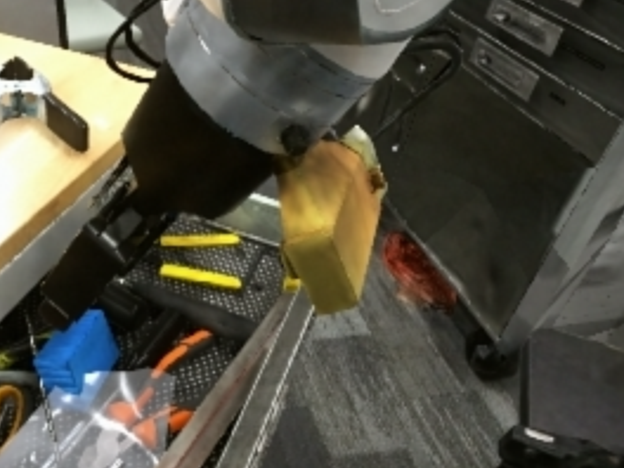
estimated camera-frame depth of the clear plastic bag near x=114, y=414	38.0 centimetres
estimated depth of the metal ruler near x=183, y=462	38.0 centimetres
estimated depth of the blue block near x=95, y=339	40.6 centimetres
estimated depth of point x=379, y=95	184.5 centimetres
